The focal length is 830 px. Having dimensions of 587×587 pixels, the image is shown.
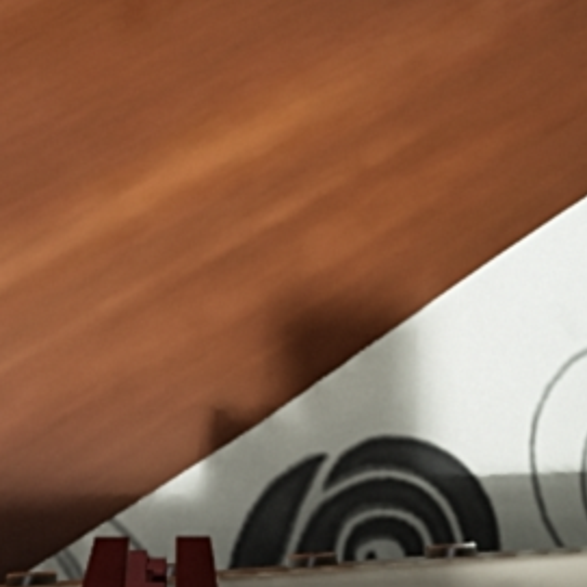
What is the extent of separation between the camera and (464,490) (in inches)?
6.66

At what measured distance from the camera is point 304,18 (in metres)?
0.199

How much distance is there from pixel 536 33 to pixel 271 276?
3.56 inches

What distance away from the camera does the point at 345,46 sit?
0.649ft

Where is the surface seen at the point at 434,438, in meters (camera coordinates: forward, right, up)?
(0.171, 0.026, -0.027)

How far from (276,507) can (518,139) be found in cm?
9.9

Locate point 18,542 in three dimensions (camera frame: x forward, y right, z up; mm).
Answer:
(157, -52, -47)

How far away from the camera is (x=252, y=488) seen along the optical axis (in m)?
0.164

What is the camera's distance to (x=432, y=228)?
0.187 metres

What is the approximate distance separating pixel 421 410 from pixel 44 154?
0.097 m

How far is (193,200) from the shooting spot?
0.182m

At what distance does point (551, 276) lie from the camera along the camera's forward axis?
184mm

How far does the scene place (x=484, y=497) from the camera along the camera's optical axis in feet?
0.555

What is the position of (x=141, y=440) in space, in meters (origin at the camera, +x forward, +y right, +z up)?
(0.166, -0.030, -0.029)

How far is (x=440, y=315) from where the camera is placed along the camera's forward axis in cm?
17.9
